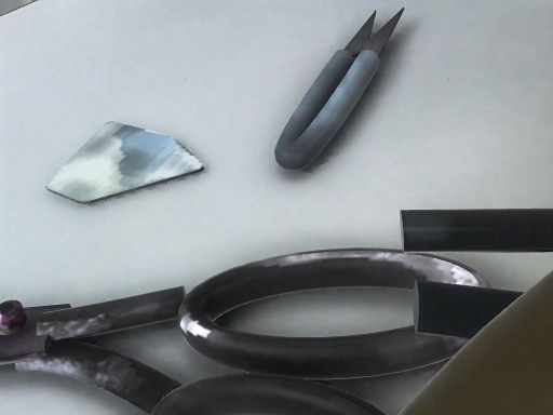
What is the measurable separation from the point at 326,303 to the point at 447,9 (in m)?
0.181

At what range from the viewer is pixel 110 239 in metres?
0.317

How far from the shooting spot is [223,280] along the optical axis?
0.268m

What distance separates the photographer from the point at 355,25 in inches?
15.92

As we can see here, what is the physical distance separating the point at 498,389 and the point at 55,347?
211 mm

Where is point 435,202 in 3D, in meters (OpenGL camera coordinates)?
(0.051, 0.002, -0.296)

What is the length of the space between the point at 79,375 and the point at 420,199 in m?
0.119

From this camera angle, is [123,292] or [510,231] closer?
[510,231]

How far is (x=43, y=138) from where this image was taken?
382mm

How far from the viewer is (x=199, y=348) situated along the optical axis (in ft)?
0.836

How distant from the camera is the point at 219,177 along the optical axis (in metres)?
0.333

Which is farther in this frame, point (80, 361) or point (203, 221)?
point (203, 221)

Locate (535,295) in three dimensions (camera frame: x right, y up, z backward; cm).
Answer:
(2.3, -0.8, -8.5)

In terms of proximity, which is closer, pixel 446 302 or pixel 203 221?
pixel 446 302

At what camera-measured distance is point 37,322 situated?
0.902 feet

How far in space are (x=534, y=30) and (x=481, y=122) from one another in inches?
2.60

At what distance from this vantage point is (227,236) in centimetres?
30.5

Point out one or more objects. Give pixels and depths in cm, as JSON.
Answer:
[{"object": "small thread snips", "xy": [341, 85], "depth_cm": 34.6}, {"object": "dark scissors", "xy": [347, 356], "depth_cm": 23.6}, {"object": "flat angular shard", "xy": [120, 146], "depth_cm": 36.0}]
